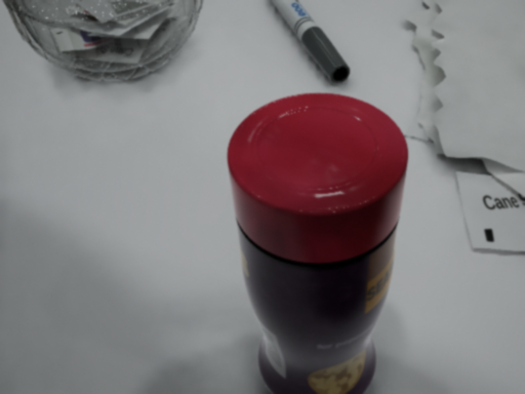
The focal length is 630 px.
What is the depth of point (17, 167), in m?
0.36
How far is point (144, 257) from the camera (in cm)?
30.6
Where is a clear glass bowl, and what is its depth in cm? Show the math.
Position in the image: (125, 46)
Opposite edges: (29, 44), (188, 38)
Apparent size = √((188 - 29)² + (44 - 38)²) = 159 px
True size ≈ 9.5 cm
Depth = focal length × true size / apparent size = 630 × 9.5 / 159 = 37.6 cm
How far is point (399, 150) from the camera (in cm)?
17.0
